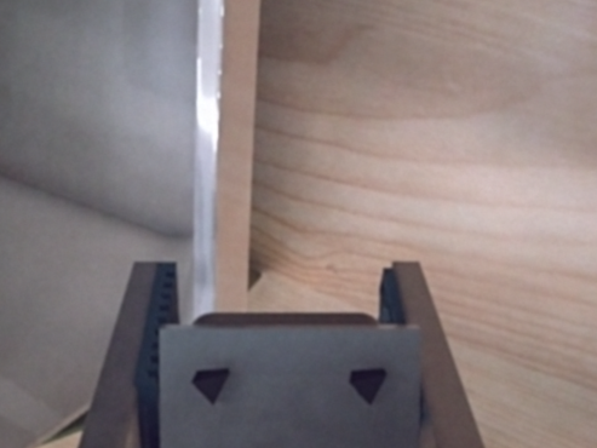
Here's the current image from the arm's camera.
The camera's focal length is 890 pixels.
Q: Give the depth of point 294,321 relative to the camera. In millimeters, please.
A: Maybe 103 mm.
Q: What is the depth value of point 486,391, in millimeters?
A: Its depth is about 263 mm.
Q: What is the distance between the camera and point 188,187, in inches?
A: About 10.6 in from the camera.
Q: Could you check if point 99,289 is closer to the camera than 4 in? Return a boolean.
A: False
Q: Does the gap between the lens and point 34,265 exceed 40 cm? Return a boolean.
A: False
